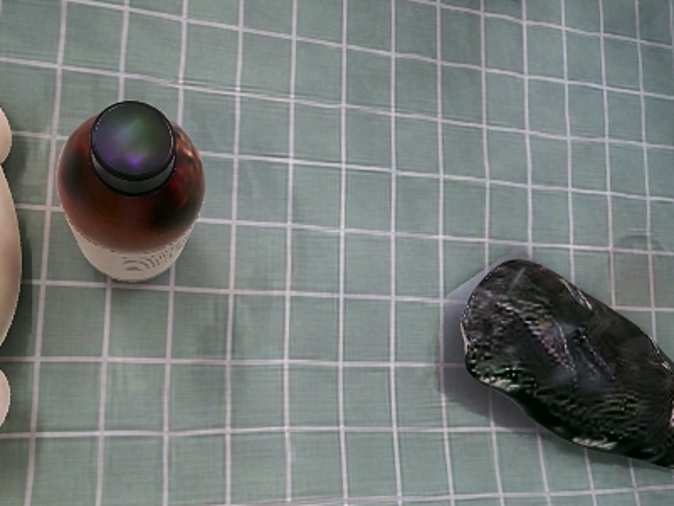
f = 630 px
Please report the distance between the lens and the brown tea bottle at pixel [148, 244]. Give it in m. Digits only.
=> 0.272
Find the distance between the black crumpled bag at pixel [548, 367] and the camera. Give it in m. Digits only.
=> 0.450
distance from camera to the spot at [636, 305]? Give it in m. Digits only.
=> 0.522
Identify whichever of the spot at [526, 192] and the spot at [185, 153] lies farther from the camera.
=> spot at [526, 192]
